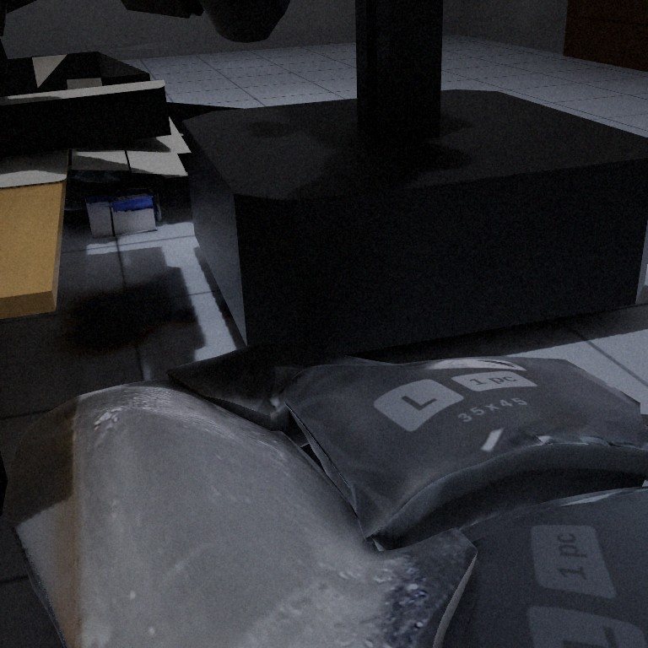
the blue white box at (x=135, y=213) camera range:
160.2 centimetres
range to the spot at (x=488, y=262):
101.3 centimetres
3D distance between the spot at (x=608, y=589) and the blue white box at (x=135, y=213):
125.1 centimetres
est. distance the spot at (x=469, y=642) to the spot at (x=469, y=211):
55.7 centimetres
sensor-to-spot at (x=396, y=399) distance:
74.8 centimetres
estimated depth of the spot at (x=469, y=211):
97.5 centimetres
the spot at (x=608, y=589) camera distance:
58.6 centimetres
camera distance difference the spot at (x=323, y=305) vs the spot at (x=563, y=489):
22.9 centimetres
